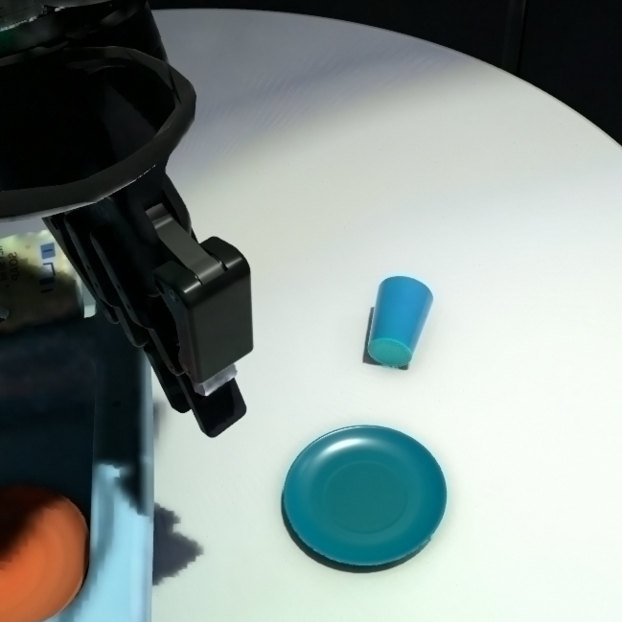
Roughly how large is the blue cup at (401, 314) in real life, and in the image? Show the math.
Physical size: about 6.2 cm
Opposite edges: (391, 365), (409, 277)
Size in pixels = sqrt((409 - 391)^2 + (365 - 277)^2) = 90 px
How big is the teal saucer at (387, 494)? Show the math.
Physical size: about 9.7 cm
Opposite edges: (283, 495), (446, 495)
Size in pixels = 446 - 283 = 163 px
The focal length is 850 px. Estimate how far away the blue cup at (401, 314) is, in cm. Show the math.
Distance = focal length * physical size / size in pixels = 850 * 6.2 / 90 = 58.6 cm
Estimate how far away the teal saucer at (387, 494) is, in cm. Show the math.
Distance = focal length * physical size / size in pixels = 850 * 9.7 / 163 = 50.6 cm
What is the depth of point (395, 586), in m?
0.479
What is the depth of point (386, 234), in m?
0.682
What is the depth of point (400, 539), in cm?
49.3
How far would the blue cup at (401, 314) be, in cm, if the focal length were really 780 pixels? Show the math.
Distance = focal length * physical size / size in pixels = 780 * 6.2 / 90 = 53.7 cm
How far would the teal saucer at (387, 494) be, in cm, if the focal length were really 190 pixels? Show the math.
Distance = focal length * physical size / size in pixels = 190 * 9.7 / 163 = 11.3 cm
